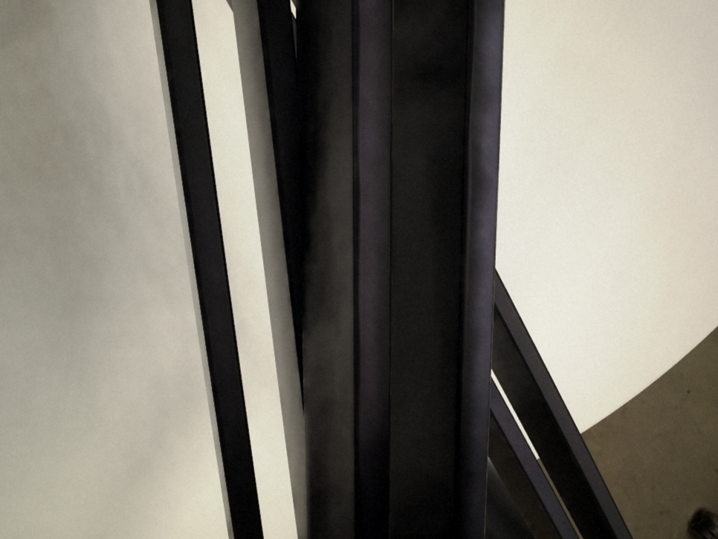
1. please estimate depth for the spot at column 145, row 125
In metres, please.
Approx. 0.296 metres
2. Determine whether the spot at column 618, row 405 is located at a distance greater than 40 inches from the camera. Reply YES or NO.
NO
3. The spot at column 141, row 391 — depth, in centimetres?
Approx. 31.7 centimetres
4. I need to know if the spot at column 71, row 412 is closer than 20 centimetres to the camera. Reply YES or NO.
NO
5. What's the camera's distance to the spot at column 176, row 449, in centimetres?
Approx. 32.7 centimetres
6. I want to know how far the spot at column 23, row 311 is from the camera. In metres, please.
Approx. 0.295 metres
